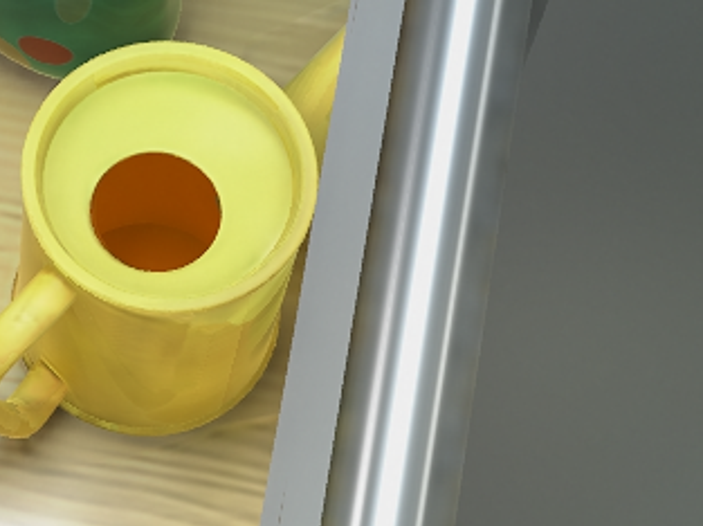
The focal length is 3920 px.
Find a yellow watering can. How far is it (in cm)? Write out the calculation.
Position in the image: (194, 156)
Edge pixels: (20, 186), (293, 265)
Size in pixels = sqrt((293 - 20)^2 + (265 - 186)^2) = 284 px
True size ≈ 9.1 cm
Depth = focal length * true size / size in pixels = 3920 * 9.1 / 284 = 125.6 cm
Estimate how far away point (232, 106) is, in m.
1.28
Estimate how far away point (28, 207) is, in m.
1.25
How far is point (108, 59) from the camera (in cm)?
127.2
